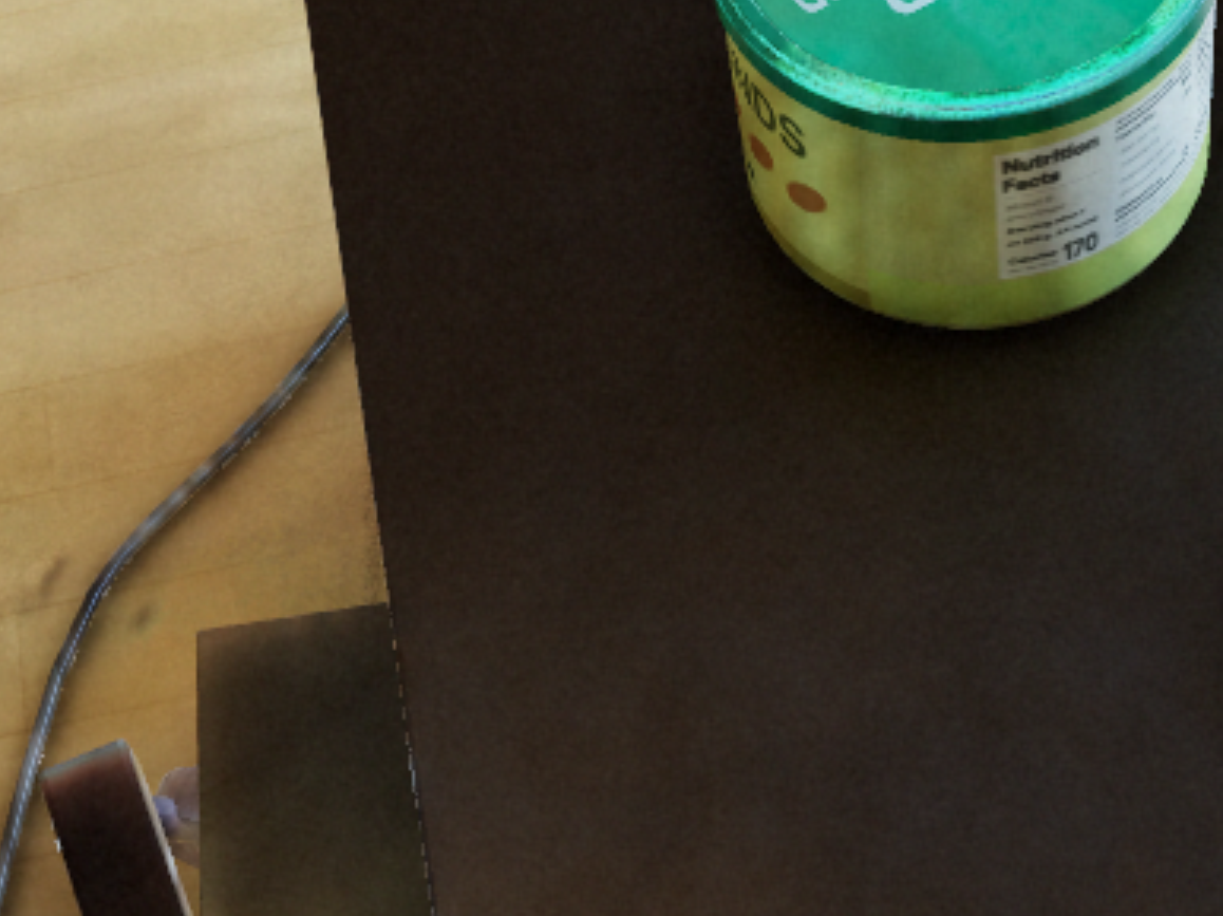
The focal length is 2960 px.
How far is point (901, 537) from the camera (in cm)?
49.7
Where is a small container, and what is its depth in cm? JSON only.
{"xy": [929, 213], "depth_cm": 49.5}
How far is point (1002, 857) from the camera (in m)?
0.46
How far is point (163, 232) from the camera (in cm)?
151.8
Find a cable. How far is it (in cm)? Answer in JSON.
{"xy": [261, 416], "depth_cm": 142.8}
